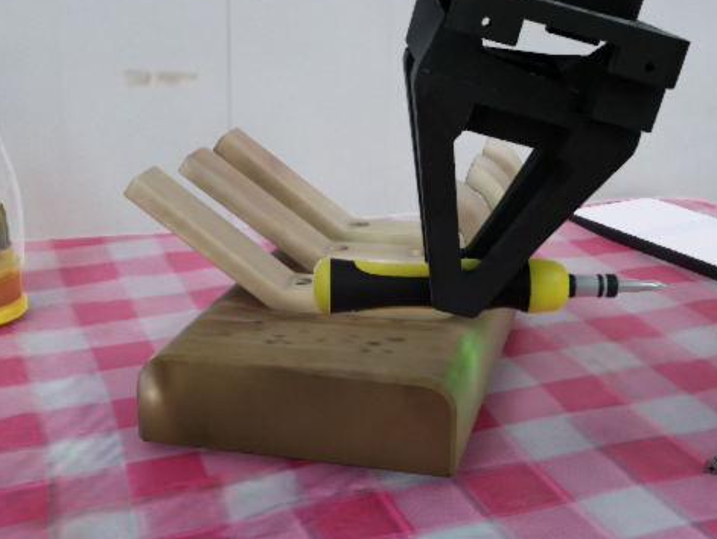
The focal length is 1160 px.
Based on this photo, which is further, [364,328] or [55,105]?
[55,105]

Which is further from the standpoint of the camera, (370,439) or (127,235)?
(127,235)

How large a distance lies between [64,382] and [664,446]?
0.850 ft

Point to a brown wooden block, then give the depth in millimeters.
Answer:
(317,408), 431 millimeters

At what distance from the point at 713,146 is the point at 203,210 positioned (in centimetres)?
44.9

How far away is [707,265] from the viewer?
2.119 ft

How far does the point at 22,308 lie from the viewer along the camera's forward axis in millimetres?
591

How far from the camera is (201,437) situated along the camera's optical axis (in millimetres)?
447

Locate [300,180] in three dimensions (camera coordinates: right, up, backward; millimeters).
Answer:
(-29, 45, -581)

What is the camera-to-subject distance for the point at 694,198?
795 mm

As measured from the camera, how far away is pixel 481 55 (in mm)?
321

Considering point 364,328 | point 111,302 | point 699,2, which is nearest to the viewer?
point 364,328

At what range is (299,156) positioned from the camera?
2.437 feet

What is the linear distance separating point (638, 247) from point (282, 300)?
29.2 centimetres

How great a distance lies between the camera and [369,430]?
1.403 feet

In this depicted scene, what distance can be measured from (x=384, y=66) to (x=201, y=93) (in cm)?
11.7

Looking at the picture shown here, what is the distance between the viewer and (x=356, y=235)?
1.853 feet

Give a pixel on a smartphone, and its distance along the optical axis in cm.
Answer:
[694, 250], 66.9 cm

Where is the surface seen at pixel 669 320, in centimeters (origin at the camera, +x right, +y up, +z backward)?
(15.7, -2.6, -58.0)
